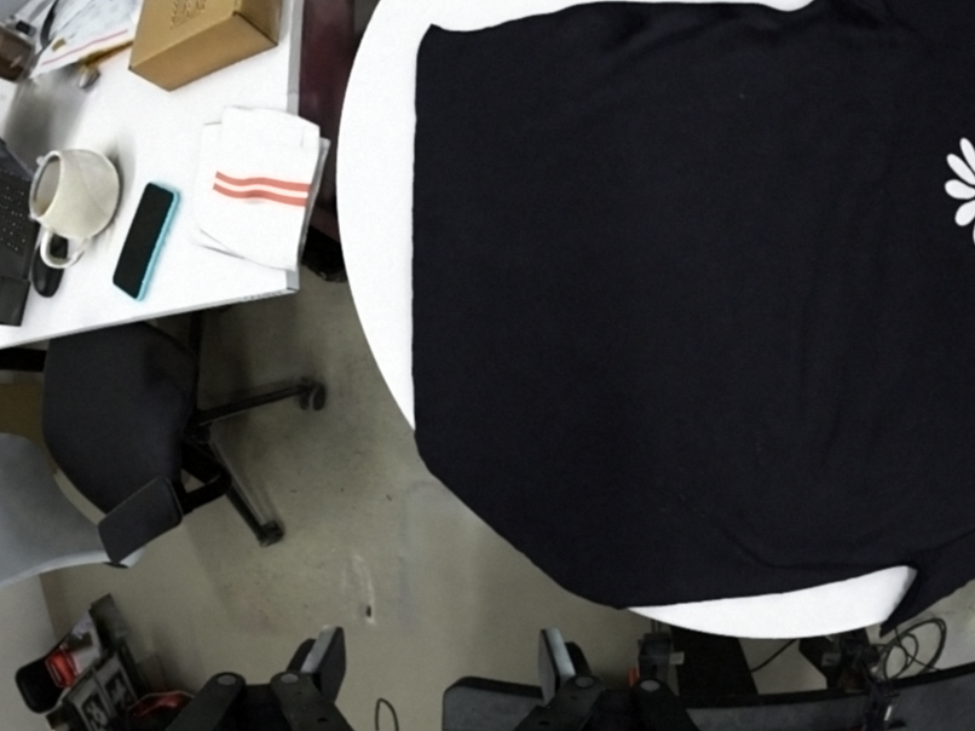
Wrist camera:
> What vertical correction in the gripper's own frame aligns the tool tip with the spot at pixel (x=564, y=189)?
0.250 meters up
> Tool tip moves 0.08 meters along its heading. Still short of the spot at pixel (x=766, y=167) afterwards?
yes
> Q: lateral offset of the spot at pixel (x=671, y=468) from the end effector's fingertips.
0.174 meters right
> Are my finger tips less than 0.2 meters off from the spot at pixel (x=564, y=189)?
no
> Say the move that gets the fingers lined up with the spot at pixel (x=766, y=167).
0.261 meters right and 0.263 meters up
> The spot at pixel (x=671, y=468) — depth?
0.389 meters
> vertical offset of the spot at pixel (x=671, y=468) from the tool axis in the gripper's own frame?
0.021 meters up
